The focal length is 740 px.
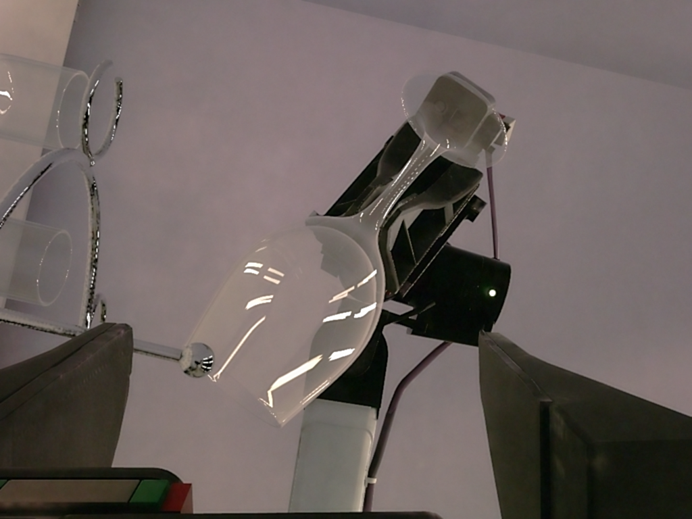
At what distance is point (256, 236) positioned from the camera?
33.76 inches

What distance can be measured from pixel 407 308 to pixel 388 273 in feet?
1.391

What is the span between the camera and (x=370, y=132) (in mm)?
861

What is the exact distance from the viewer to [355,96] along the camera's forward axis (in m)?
0.863

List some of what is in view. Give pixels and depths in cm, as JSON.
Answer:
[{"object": "clear wine glass", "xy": [281, 306], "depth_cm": 33.4}, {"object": "silver wine glass rack", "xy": [41, 324], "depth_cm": 30.6}]

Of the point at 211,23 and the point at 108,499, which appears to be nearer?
the point at 108,499

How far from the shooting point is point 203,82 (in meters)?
0.865

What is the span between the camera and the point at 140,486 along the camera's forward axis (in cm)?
9.9

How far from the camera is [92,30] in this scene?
869mm

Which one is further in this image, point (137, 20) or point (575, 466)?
point (137, 20)

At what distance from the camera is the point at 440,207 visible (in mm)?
446

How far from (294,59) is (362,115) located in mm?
103

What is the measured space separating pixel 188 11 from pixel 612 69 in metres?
0.500

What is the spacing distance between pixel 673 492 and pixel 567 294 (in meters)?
0.768

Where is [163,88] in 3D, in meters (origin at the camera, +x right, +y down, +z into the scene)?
(-0.213, -0.200, 0.865)

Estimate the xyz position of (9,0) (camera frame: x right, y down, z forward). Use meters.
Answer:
(-0.313, -0.241, 0.687)

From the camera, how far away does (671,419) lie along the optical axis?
11.9 centimetres

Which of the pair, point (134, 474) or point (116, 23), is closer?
point (134, 474)
